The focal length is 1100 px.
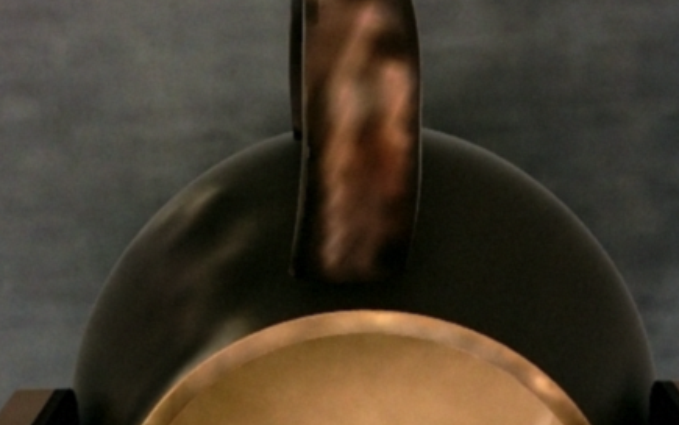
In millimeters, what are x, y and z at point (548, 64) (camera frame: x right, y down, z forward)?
(38, -27, 200)

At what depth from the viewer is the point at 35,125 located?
20.3cm

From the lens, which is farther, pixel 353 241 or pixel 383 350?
pixel 383 350

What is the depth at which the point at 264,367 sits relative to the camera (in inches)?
7.60

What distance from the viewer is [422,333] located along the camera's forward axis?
0.398 feet

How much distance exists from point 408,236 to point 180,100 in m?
0.09

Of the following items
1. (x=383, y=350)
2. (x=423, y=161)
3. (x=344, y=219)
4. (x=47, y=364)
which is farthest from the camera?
(x=47, y=364)

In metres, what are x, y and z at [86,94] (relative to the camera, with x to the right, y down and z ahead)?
(-0.046, -0.022, 0.202)

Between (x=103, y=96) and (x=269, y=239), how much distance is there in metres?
0.08

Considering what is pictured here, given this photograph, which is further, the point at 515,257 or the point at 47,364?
the point at 47,364

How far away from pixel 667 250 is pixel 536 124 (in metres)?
0.04

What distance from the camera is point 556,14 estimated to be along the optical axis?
0.20 m

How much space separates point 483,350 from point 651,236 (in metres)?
0.10

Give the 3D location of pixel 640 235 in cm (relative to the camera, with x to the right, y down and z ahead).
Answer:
(5.7, 0.4, 20.7)

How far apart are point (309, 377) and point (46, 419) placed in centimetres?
6.9

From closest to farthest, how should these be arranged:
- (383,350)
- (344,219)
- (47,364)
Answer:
1. (344,219)
2. (383,350)
3. (47,364)

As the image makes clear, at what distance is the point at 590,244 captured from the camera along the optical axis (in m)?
0.15

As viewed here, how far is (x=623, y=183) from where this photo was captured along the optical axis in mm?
205

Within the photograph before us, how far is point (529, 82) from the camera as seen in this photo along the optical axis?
0.20 m

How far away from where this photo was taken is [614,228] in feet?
0.68

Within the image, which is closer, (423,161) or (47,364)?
(423,161)

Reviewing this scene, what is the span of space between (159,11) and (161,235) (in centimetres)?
6.3

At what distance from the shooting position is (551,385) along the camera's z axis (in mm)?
123
